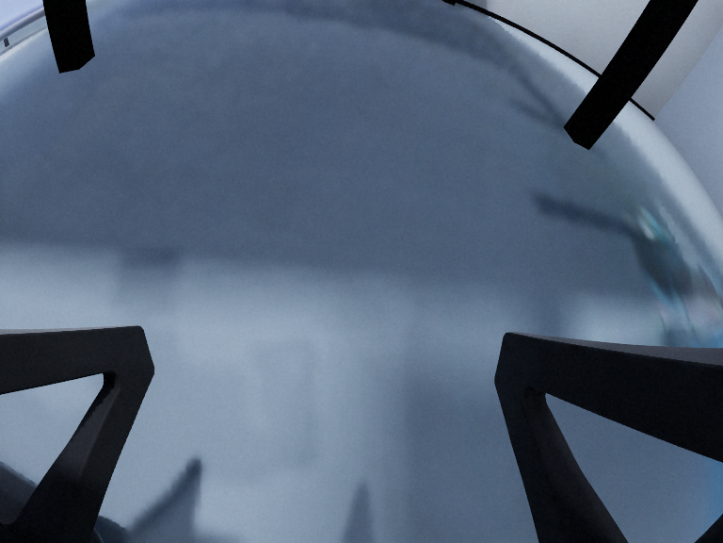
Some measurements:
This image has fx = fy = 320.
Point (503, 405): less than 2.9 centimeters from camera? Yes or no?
no
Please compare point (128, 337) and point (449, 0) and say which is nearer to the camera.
point (128, 337)
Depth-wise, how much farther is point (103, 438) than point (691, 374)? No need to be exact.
3 centimeters
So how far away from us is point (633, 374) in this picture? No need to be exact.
3 centimeters
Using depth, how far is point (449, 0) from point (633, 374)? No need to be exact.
162 centimeters
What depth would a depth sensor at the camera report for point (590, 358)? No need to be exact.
4 centimeters
